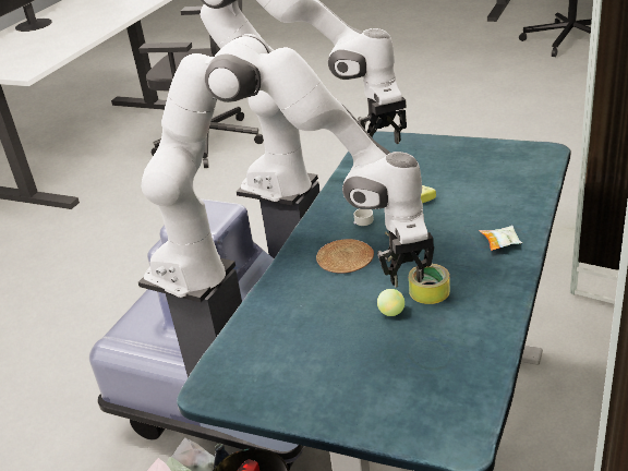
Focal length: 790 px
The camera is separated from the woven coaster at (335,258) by 2.12 m.
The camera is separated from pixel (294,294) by 2.02 m.
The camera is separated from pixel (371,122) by 2.24 m.
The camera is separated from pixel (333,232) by 2.24 m.
